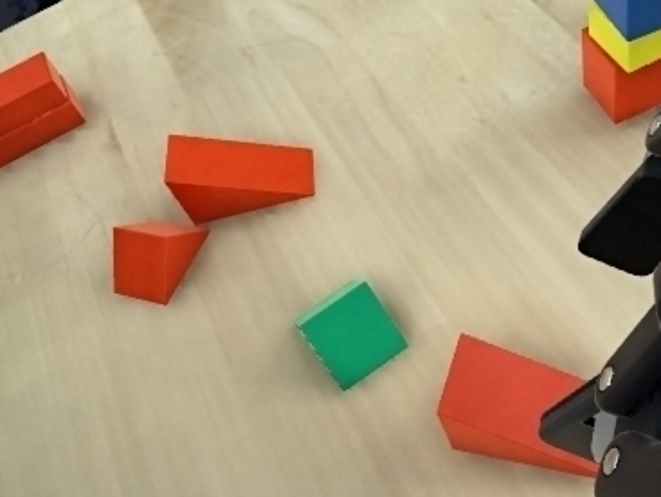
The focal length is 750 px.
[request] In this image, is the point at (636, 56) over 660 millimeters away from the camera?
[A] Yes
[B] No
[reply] [B] No
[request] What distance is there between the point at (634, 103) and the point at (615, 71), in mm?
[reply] 22 millimeters
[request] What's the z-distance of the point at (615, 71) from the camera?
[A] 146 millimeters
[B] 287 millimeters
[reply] [B] 287 millimeters
